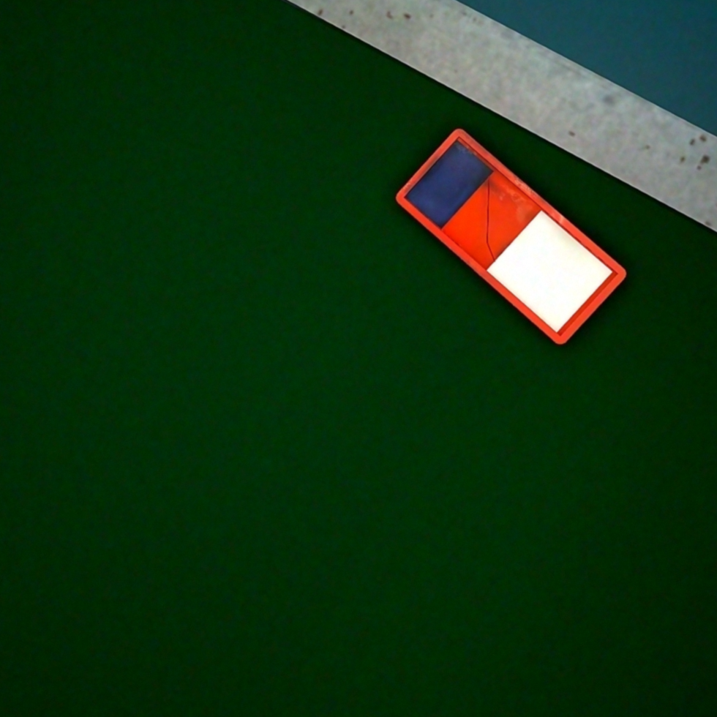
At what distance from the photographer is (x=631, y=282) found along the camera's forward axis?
588mm

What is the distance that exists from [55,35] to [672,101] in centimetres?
35.6

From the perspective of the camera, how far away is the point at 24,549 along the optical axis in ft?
2.061

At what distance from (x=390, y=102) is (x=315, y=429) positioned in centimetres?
18.8

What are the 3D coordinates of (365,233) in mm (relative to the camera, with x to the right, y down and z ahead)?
(4, -70, 611)

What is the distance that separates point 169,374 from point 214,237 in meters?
0.082

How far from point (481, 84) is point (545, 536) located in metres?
0.248

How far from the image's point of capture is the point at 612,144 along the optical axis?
590 millimetres

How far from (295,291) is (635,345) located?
188mm

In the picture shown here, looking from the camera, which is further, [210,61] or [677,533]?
[210,61]

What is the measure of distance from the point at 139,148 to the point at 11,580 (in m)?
0.260

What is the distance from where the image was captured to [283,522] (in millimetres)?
607

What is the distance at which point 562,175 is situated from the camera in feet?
1.960

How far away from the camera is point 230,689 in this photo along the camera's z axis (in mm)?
605

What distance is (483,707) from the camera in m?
0.585

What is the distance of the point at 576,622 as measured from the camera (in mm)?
581

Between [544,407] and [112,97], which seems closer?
[544,407]

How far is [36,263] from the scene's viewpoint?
639 mm

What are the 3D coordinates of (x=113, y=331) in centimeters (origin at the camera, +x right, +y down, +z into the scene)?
(-14.1, -1.6, 62.9)

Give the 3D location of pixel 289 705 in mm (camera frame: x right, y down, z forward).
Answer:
(-38, 190, 600)
